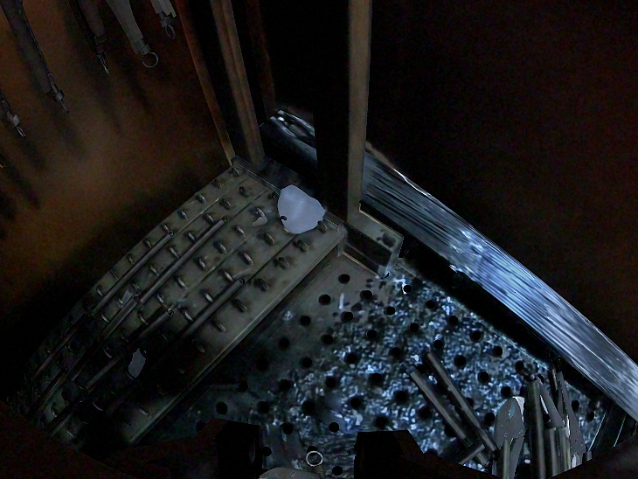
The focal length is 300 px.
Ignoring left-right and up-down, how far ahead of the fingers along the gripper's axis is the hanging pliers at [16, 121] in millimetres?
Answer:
Roughly 84 mm.
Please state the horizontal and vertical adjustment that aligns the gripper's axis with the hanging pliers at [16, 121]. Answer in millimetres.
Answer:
360 mm to the left, 223 mm up.
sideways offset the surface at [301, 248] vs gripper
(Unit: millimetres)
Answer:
31 mm to the left.
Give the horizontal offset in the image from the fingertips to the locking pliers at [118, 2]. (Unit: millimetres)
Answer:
241 mm to the left.
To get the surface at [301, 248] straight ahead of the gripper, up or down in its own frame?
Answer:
Up.
